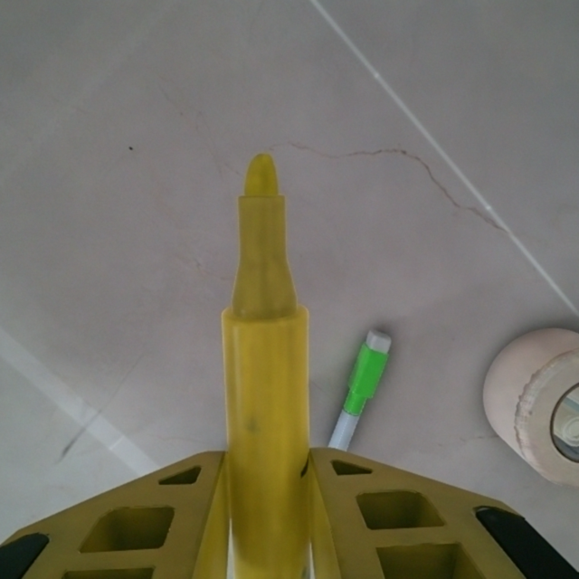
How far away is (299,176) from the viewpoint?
0.764ft

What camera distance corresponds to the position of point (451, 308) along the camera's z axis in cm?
25.0

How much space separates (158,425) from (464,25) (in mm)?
245

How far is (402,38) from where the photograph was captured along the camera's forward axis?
0.225m

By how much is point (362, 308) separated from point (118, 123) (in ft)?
0.478

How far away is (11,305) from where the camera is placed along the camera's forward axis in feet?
0.767

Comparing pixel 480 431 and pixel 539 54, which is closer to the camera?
pixel 539 54

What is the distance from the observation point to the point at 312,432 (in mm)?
256

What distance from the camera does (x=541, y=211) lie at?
24.4 cm

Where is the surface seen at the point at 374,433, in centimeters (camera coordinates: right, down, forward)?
(4.6, 7.7, 25.9)

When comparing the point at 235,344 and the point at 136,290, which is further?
the point at 136,290

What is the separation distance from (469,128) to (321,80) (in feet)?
0.247

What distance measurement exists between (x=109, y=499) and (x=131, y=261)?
175mm

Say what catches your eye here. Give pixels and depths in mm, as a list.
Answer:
- yellow pen (274,457): 83 mm
- light green pen cap (360,382): 239 mm

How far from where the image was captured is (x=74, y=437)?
0.247m

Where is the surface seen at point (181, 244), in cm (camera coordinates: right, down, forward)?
(-5.2, -2.2, 23.4)

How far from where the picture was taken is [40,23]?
21.4cm
